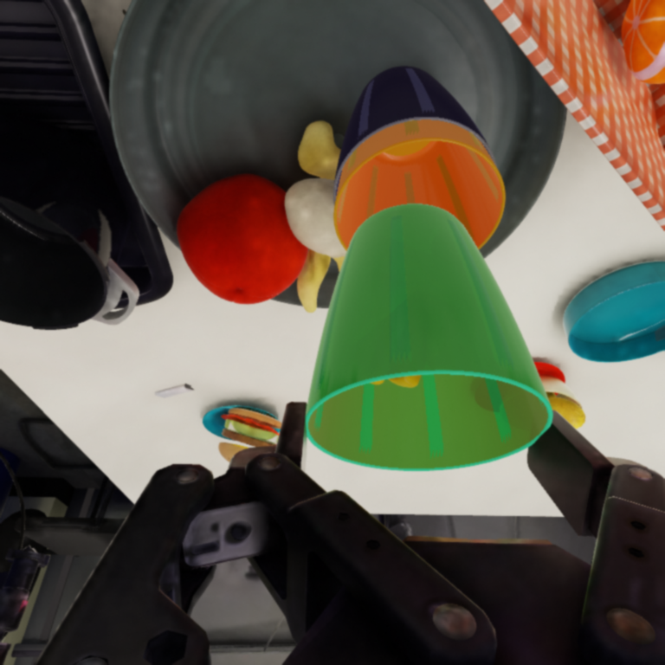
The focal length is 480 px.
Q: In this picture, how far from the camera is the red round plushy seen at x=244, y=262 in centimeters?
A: 28.0 centimetres
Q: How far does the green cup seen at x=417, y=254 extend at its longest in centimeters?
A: 9.3 centimetres
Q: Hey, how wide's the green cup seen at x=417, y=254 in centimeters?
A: 6.5 centimetres
